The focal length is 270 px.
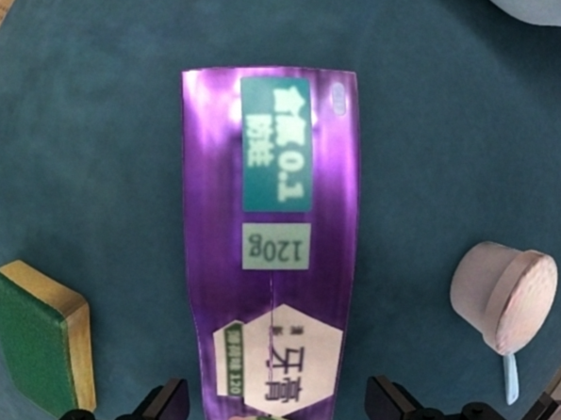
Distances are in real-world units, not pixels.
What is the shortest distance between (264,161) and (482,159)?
13.1 centimetres

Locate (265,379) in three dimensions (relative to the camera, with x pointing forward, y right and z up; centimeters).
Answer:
(8.8, -0.5, -6.4)

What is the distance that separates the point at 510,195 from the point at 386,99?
0.349 ft

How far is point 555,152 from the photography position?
12.7cm

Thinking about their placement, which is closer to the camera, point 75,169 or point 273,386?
point 273,386

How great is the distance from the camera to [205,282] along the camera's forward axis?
0.261 ft

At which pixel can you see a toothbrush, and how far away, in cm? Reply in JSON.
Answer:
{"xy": [512, 377], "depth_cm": 14.5}

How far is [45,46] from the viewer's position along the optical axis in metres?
0.097

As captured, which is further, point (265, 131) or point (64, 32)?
point (64, 32)

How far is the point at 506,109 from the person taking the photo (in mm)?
120

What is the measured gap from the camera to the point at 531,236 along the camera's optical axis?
13.4 centimetres

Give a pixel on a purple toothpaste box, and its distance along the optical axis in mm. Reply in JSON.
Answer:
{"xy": [276, 156], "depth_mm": 77}

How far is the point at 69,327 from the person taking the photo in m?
0.100

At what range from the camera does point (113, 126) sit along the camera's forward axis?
10.9 centimetres

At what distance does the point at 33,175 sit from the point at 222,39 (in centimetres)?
13.2

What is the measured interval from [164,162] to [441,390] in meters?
0.239

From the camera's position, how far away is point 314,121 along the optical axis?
77mm

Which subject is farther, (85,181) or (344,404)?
(344,404)

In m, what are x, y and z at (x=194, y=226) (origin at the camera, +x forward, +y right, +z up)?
(0.077, -0.026, -0.005)
